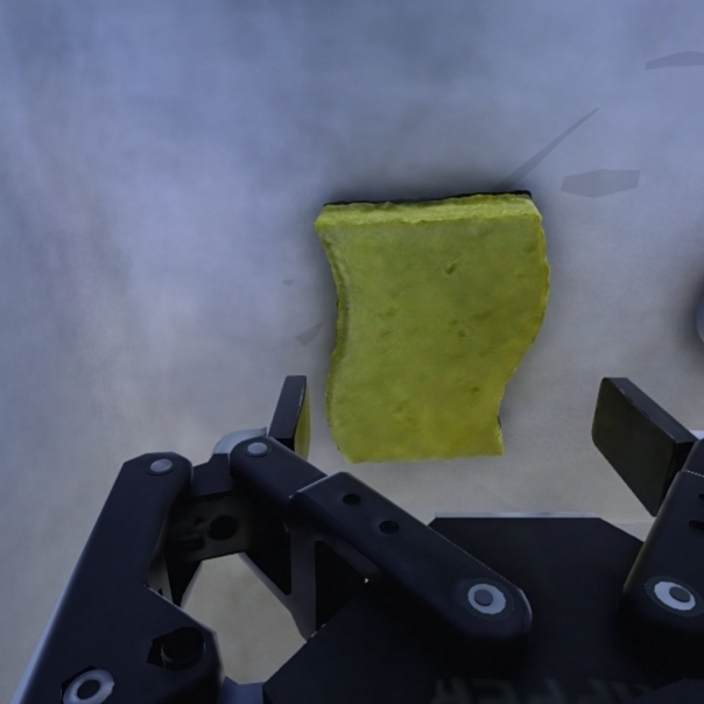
I'd like the distance from the camera to the yellow green sponge @ x=480, y=262. Give it in centimeters. No need to be exact. Number only.
17

Estimate the distance from the camera to pixel x=113, y=174. Give it in centimeters. No need to be exact. Number only.
17

For this image, determine the depth of pixel x=515, y=591. Give it in centimeters. No need to be exact. Number only.
7

Depth to pixel x=428, y=487, please. Give it in centimeters. No need to be exact. Number only.
29

Pixel x=617, y=287 closer than pixel x=684, y=527? True or false?
False.

Need depth of pixel x=154, y=584 from the camera. Give it in centimeters. No need to be exact. Number only.
9

Checking: how far is pixel x=647, y=115 from my camera right now? Give it in centimeters. No need to be exact. Number only.
17

